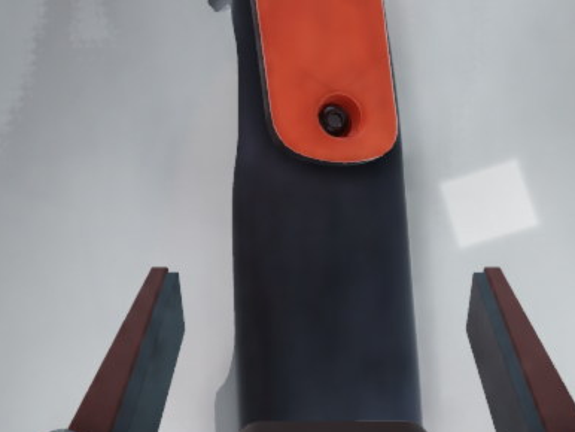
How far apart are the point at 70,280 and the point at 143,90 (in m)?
0.091

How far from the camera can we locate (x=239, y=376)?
22.9 cm

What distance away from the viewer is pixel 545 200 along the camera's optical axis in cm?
26.2

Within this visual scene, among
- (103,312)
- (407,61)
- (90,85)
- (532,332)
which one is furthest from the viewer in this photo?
(90,85)

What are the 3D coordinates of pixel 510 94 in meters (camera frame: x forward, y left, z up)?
(0.273, -0.087, 0.047)

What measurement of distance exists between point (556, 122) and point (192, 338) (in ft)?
0.553

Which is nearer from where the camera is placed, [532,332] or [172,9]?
[532,332]

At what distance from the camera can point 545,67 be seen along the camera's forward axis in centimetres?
27.1

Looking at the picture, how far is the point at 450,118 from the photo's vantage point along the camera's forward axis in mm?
279

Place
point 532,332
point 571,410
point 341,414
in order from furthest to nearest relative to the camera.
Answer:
point 341,414 > point 532,332 > point 571,410

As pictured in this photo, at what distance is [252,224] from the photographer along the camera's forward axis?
0.744 ft

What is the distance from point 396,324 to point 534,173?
86 mm

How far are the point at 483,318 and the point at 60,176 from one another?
224 millimetres

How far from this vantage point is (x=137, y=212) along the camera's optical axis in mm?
314

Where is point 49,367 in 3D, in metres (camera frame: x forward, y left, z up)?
(0.314, 0.104, -0.067)

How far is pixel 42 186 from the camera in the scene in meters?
0.332

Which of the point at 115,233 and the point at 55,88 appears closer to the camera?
the point at 115,233

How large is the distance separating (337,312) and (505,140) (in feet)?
0.338

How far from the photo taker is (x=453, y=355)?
0.262 metres

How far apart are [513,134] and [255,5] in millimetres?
111

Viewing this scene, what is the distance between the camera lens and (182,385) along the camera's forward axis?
11.54 inches

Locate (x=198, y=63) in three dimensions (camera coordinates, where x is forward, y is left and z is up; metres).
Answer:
(0.318, 0.039, 0.068)

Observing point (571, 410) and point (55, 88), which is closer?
point (571, 410)
